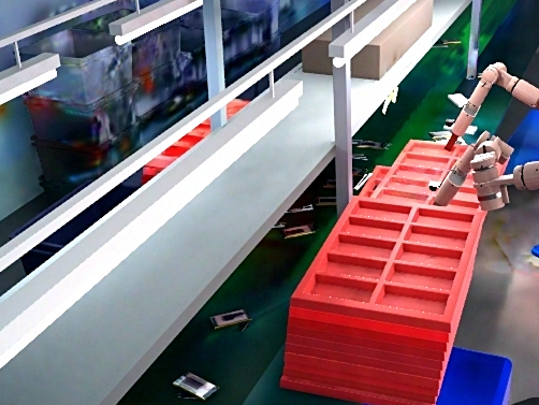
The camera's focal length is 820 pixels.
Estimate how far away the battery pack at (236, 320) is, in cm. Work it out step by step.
True size ≈ 11.1 cm
Opposite edges: (213, 326), (251, 318)
Size in pixels = √((251 − 213)² + (326 − 318)²) = 39 px
Distance from the camera = focal length × true size / size in pixels = 820 × 11.1 / 39 = 233.4 cm
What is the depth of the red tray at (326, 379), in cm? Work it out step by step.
True size ≈ 39.8 cm
Opposite edges: (283, 371), (436, 400)
Size in pixels = √((436 − 283)² + (400 − 371)²) = 156 px
Distance from the camera = focal length × true size / size in pixels = 820 × 39.8 / 156 = 209.2 cm
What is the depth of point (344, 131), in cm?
241.4
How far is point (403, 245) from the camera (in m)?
2.247
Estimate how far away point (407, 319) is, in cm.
194.6
